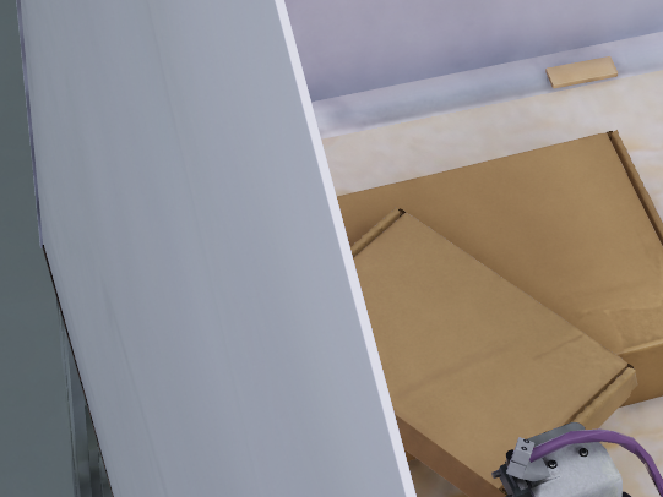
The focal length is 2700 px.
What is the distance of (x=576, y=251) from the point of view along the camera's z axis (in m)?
1.81

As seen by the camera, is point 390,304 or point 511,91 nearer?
point 390,304

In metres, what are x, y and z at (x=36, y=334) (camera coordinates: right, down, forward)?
(-0.305, 0.089, 2.785)

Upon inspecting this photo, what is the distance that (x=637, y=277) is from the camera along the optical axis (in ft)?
5.91

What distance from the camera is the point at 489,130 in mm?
1962

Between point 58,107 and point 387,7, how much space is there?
1.018 ft

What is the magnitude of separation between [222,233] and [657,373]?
27.29 inches

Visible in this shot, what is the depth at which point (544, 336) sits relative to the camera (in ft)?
5.68

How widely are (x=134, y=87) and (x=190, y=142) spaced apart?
0.511 feet

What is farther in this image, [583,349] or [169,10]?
[583,349]

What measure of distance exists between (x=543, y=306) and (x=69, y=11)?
1.278 ft

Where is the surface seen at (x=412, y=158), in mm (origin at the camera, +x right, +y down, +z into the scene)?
(58, -65, 1944)

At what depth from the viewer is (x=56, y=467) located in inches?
105.61

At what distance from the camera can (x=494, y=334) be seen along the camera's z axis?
1729 millimetres

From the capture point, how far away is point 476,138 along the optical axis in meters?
1.96

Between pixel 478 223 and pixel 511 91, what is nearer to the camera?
pixel 478 223

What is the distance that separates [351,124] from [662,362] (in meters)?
0.32

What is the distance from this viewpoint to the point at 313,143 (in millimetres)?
802

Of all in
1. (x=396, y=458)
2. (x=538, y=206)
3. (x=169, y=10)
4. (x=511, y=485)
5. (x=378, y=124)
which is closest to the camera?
(x=396, y=458)

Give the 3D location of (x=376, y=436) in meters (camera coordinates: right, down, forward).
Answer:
(0.013, 0.054, 0.777)

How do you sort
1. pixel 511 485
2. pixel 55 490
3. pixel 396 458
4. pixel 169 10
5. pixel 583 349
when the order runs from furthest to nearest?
pixel 55 490 → pixel 583 349 → pixel 511 485 → pixel 169 10 → pixel 396 458

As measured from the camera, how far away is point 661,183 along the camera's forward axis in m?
1.94

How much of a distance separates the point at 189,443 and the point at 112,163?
0.18 metres
